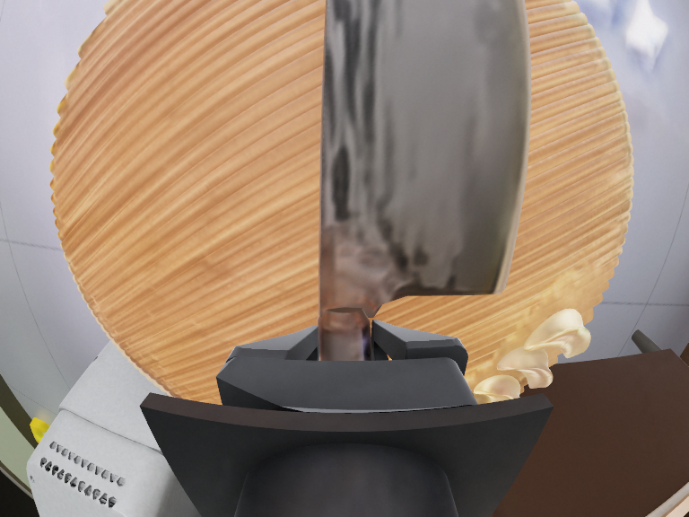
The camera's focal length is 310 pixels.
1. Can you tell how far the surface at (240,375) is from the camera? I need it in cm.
Estimated at 7.8 centimeters.
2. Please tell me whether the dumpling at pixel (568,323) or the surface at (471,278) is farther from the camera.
That's the dumpling at pixel (568,323).
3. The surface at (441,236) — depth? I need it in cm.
About 13.7 centimeters from the camera.
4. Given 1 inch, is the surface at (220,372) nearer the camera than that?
No
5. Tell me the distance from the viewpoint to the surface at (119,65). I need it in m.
Depth: 0.123 meters.
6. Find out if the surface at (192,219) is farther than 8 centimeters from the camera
Yes
